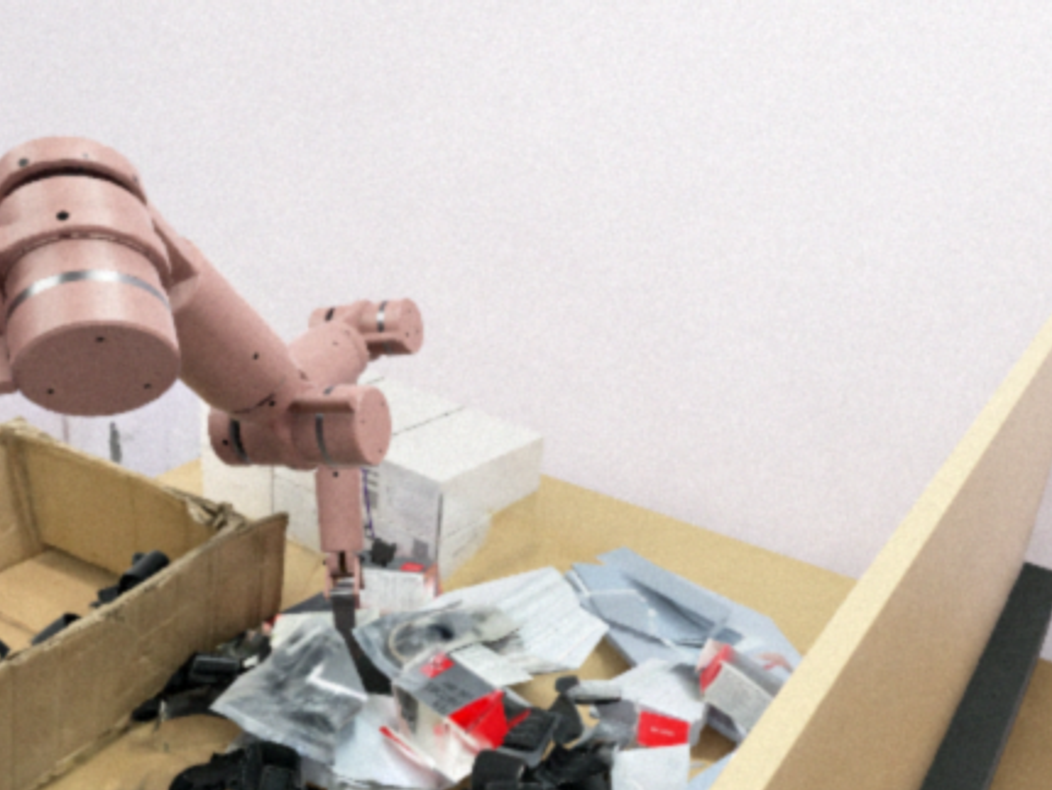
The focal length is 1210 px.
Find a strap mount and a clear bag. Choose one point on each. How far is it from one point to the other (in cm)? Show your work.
Strap mount: pixel (561, 722), depth ≈ 109.3 cm
Clear bag: pixel (404, 629), depth ≈ 114.5 cm
Difference across the image ≈ 17.2 cm
Depth difference = 114.5 - 109.3 = 5.2 cm
Total distance = sqrt(difference across the image^2 + depth difference^2) = sqrt(17.2^2 + 5.2^2) = 18.0 cm
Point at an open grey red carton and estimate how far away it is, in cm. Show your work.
Pixel: (461, 730)
Edge pixels: (408, 672), (503, 736)
Apparent size = sqrt((503 - 408)^2 + (736 - 672)^2) = 115 px
Real size ≈ 10.7 cm
Depth = focal length * real size / apparent size = 1210 * 10.7 / 115 = 112.6 cm
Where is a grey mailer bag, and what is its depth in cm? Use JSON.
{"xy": [634, 602], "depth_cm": 140.8}
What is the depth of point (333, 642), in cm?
111.0
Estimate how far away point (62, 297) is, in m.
0.632
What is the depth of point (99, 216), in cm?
66.1
